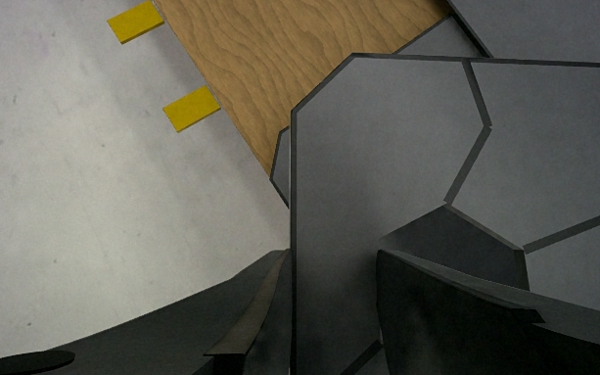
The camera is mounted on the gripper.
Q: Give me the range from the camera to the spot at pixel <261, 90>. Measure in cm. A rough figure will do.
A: Estimated at 19 centimetres.
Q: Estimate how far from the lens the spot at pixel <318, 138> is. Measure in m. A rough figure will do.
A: That's 0.10 metres.
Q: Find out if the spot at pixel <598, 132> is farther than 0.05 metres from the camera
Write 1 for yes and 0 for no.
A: 1
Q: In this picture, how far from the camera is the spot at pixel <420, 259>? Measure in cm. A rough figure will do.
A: About 8 centimetres.
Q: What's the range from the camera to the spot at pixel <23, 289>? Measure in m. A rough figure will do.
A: It's roughly 0.28 metres from the lens.
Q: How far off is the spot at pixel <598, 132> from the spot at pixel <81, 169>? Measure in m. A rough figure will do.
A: 0.30 metres
